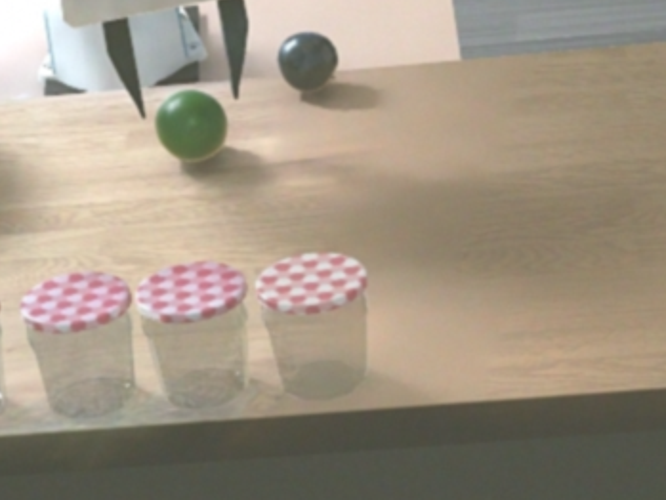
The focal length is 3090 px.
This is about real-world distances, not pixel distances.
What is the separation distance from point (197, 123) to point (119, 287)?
1.272 feet

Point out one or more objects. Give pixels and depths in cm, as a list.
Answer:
- glass jar (334,367): 243.3 cm
- green lemon (195,121): 281.9 cm

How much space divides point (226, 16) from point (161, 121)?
0.114 m

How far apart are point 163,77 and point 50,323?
3.262 ft

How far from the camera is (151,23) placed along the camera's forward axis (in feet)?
11.044

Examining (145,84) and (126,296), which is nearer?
(126,296)

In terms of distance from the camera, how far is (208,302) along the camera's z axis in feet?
7.943

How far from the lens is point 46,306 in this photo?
8.026 ft

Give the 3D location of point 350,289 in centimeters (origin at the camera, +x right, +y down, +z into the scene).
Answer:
(1.3, 3.1, 241.3)

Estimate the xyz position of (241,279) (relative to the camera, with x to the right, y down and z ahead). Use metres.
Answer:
(-0.072, 0.023, 2.448)

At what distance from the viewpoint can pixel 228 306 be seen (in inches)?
95.21

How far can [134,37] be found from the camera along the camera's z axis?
3357 millimetres

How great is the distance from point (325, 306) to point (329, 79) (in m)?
0.609

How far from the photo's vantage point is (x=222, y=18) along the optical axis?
9.241 ft

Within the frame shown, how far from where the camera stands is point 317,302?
239.9cm

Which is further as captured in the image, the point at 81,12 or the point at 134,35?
the point at 134,35

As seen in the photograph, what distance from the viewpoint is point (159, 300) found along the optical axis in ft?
7.983

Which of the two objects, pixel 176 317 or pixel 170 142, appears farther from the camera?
pixel 170 142
